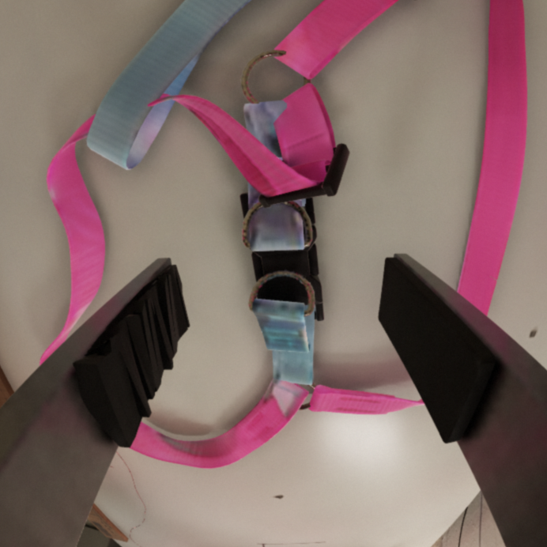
Operator: Could you tell me how far apart point (461, 344) and point (499, 105) really are?
Options: 57 mm | 119 mm | 28 mm
Robot: 119 mm
Operator: Going by depth from the camera, is point (461, 344) the nearer one relative to point (499, 105)?
Options: Yes | No
Robot: Yes
Operator: From the camera, how far is point (139, 309)?
Options: 33 mm | 162 mm | 55 mm | 95 mm
Robot: 55 mm
Operator: Let me know the depth of point (280, 312).
Options: 29 mm | 57 mm | 113 mm | 223 mm
Robot: 113 mm
Operator: Judging from the image, how far is point (315, 292) from point (0, 404)?
Options: 492 mm | 263 mm
Robot: 263 mm
